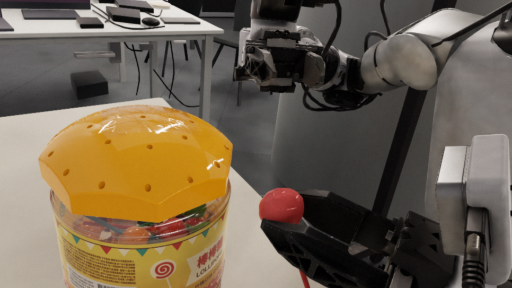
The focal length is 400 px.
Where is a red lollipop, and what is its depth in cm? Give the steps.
Pixel: (272, 202)
Edges: (259, 202), (304, 207)
Size in pixels = √((304 - 259)² + (207 - 202)²) = 45 px
Physical size ≈ 2.8 cm
Depth = focal length · physical size / size in pixels = 400 · 2.8 / 45 = 24.9 cm
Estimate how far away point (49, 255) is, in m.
0.478
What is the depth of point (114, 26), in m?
1.730
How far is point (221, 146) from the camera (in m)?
0.329
